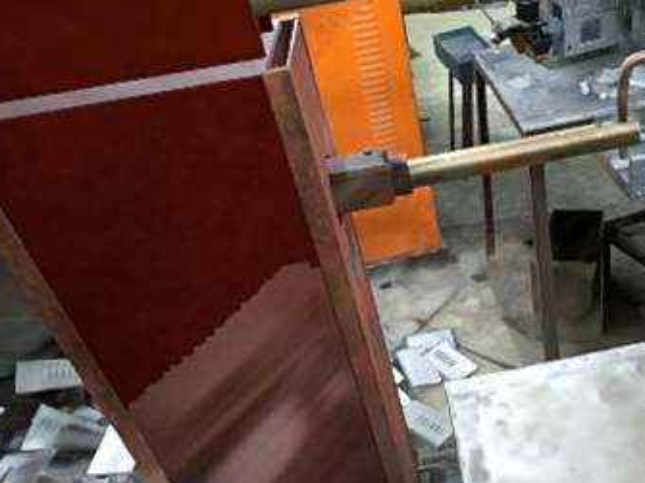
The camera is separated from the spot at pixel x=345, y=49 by 181.6cm.
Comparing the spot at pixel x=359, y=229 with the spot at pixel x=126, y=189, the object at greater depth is the spot at pixel x=359, y=229.
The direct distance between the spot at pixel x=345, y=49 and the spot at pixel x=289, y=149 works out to 106.1cm.
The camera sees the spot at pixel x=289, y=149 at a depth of 85.3cm.
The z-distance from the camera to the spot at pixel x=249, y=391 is 110.0cm.
